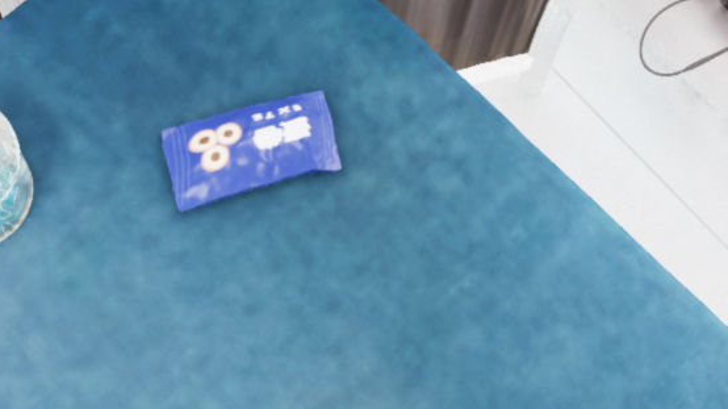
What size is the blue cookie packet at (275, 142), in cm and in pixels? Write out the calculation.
Real size ~ 12.3 cm
Edges: (169, 171), (333, 127)
Size in the image = sqrt((333 - 169)**2 + (171 - 127)**2) = 170 px
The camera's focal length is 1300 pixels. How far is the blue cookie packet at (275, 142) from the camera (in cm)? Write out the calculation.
Distance = focal length * real size / size in the image = 1300 * 12.3 / 170 = 94.1 cm
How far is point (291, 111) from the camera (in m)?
0.943
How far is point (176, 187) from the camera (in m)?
0.930
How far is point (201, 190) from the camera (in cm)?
92.6
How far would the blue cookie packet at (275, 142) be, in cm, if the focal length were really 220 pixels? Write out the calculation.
Distance = focal length * real size / size in the image = 220 * 12.3 / 170 = 15.9 cm
